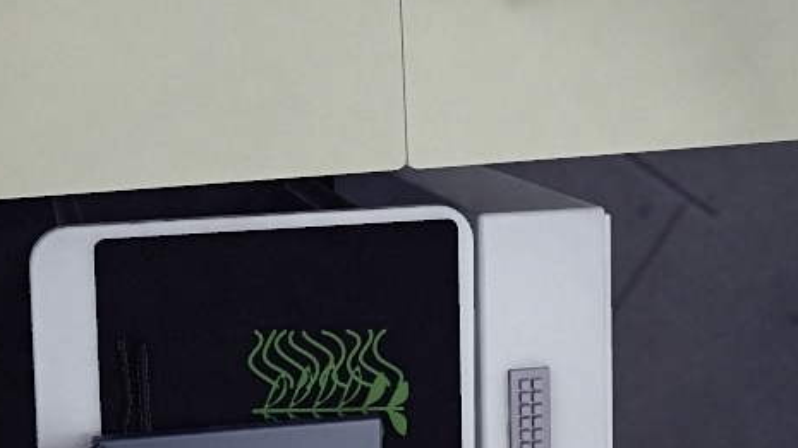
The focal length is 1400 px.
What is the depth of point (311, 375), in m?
1.275
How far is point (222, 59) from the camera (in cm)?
106.7
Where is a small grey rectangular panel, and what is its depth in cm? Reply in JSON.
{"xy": [534, 435], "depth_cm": 130.6}
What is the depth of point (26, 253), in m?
1.821
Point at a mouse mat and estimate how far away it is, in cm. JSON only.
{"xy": [368, 301], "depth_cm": 127.8}
